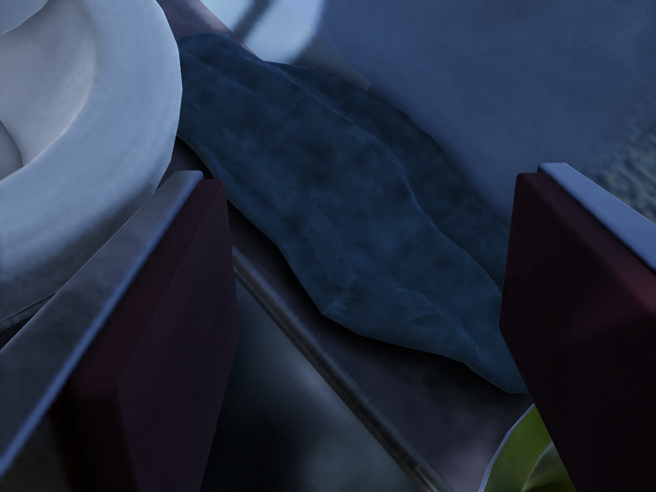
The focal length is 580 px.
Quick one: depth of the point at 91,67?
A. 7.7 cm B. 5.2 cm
A
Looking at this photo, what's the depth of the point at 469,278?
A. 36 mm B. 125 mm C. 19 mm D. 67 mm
B
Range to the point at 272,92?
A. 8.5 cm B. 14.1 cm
B
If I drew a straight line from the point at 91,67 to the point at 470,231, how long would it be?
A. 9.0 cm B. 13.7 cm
A
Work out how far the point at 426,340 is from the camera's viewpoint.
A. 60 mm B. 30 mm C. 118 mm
C
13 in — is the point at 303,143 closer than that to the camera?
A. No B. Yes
B
